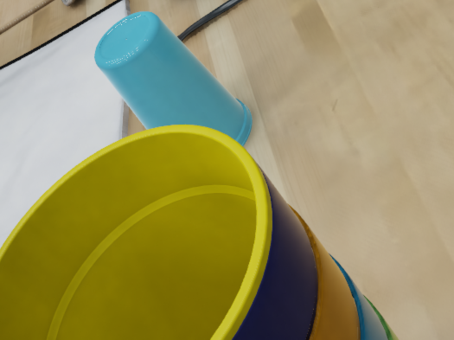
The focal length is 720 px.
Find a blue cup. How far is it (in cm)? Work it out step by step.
Location: (146, 47)
Endpoints: (140, 122), (201, 62)
Apparent size = √((201 − 140)² + (122 − 62)²) = 86 px
Real size ≈ 6.1 cm
Depth = focal length × real size / apparent size = 720 × 6.1 / 86 = 51.1 cm
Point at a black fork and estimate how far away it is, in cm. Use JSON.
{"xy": [231, 3], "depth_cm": 67.8}
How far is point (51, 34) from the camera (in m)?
0.831
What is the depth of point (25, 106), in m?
0.742
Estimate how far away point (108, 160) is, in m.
0.208
